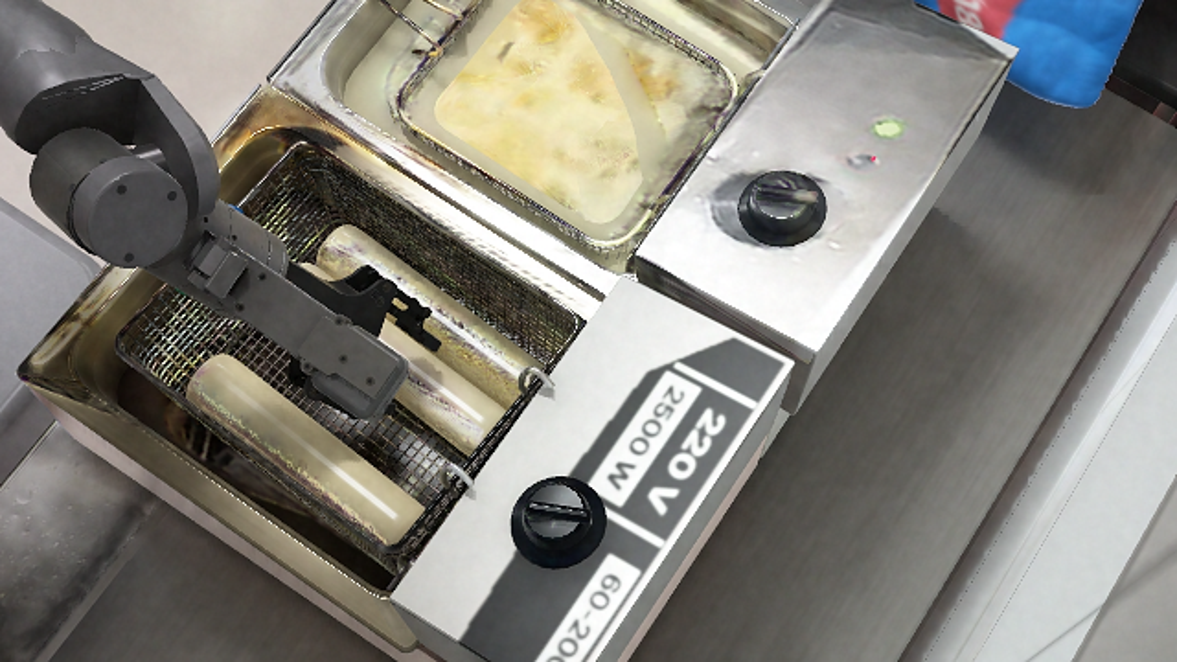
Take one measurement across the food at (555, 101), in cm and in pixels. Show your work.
Actual size ≈ 14.4 cm
Edges: (478, 51), (637, 155)
Size in the image = sqrt((637 - 478)^2 + (155 - 51)^2) = 190 px
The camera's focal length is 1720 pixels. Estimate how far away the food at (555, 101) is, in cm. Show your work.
Distance = focal length * actual size / size in the image = 1720 * 14.4 / 190 = 130.4 cm
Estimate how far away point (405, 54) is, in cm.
126.8
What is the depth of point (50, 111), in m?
0.936
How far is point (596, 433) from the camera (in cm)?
101.7
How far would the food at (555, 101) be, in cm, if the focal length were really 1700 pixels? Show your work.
Distance = focal length * actual size / size in the image = 1700 * 14.4 / 190 = 128.8 cm
